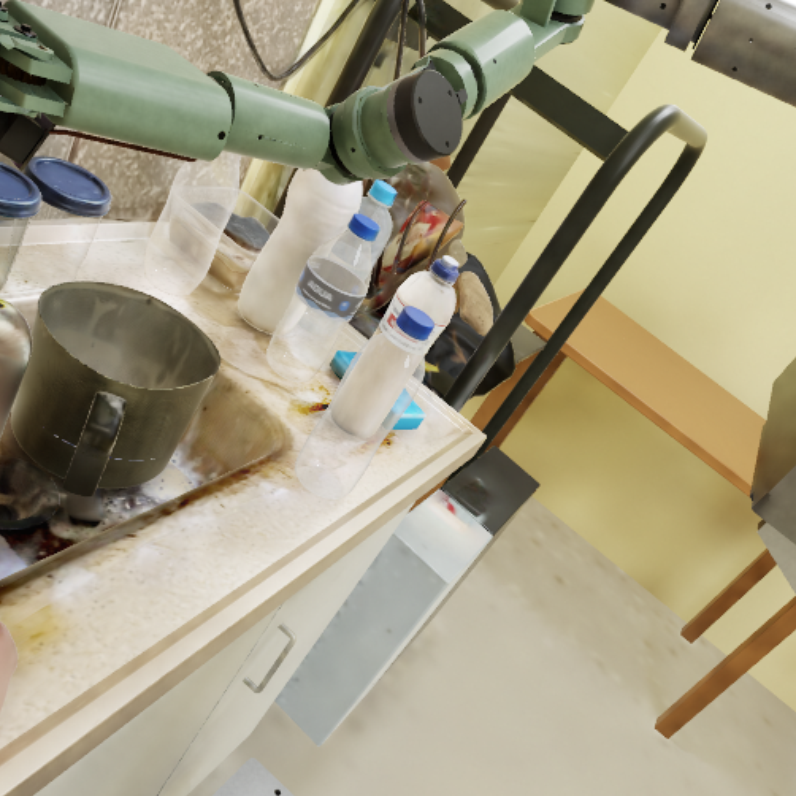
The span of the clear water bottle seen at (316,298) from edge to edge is 0.069 metres.
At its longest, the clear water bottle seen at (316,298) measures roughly 0.188 metres.
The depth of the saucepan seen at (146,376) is 0.890 metres.
